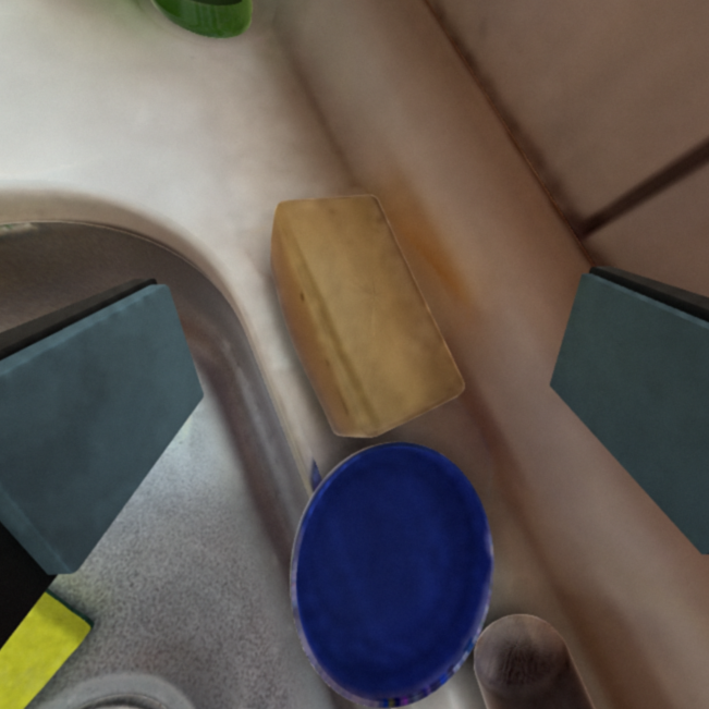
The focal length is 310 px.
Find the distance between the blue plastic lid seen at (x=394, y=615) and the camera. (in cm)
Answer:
13.0 cm
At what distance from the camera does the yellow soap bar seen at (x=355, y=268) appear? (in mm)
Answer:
115 mm
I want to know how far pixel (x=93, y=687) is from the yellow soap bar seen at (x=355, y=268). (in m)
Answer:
0.301 m
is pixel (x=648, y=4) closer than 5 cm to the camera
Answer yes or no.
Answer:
no
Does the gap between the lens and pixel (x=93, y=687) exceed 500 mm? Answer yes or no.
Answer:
no
